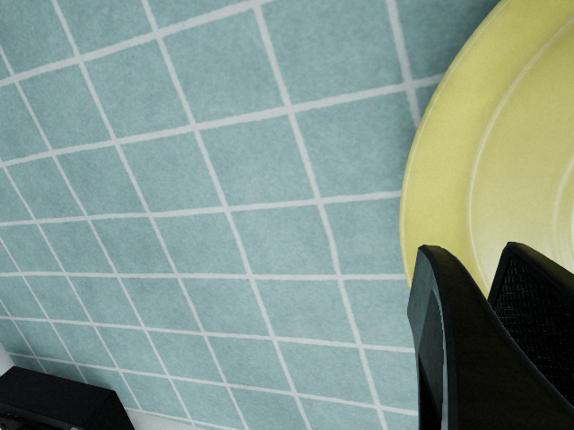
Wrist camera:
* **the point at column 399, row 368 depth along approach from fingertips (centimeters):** 7.2
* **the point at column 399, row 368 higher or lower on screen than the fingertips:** lower
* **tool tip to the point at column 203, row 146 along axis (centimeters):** 12.1
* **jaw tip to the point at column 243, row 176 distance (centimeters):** 12.7
